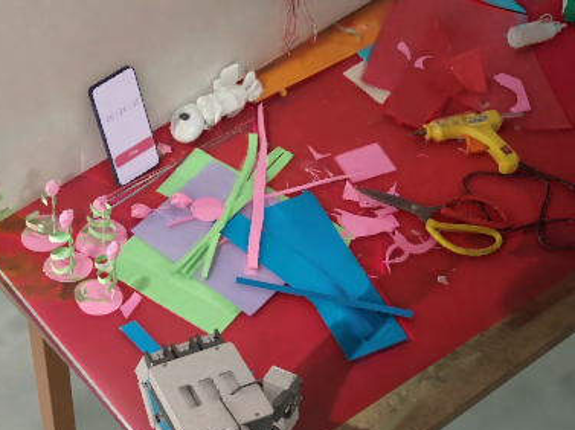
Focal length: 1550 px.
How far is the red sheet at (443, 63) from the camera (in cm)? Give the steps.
Actual size ≈ 24.4 cm
Endpoints: (367, 63), (539, 65)
Apparent size = sqrt((539 - 367)^2 + (65 - 63)^2) = 172 px
Depth = focal length * actual size / apparent size = 1550 * 24.4 / 172 = 219.9 cm
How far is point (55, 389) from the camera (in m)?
2.347
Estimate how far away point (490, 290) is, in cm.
196.7
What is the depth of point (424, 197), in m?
2.066
